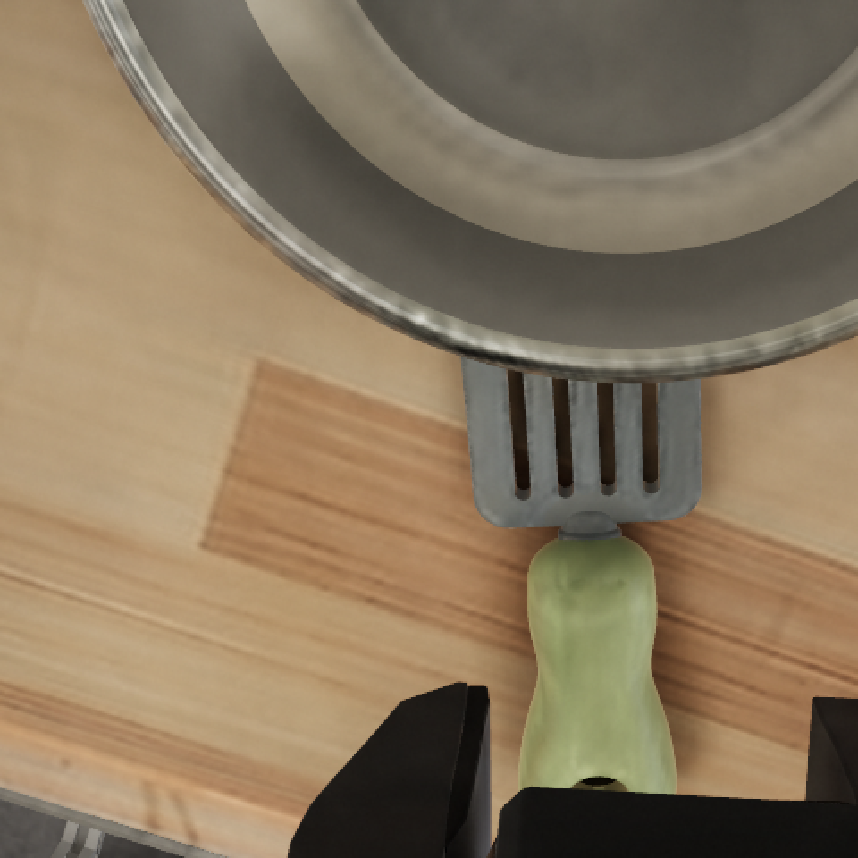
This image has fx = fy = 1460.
- the point at (699,93) along-axis offset from fingertips (centimetres): 4.2
- fingers to the point at (142,640) forward along the gripper's pointing direction (centimetres): 4.3
- wrist image vertical delta from the gripper's centerline to the point at (699,93) (centimetres): up 8.0
- the point at (142,640) L/R of the jaws: left
- side offset from the fingertips to the point at (699,93) (centimetres): right 0.7
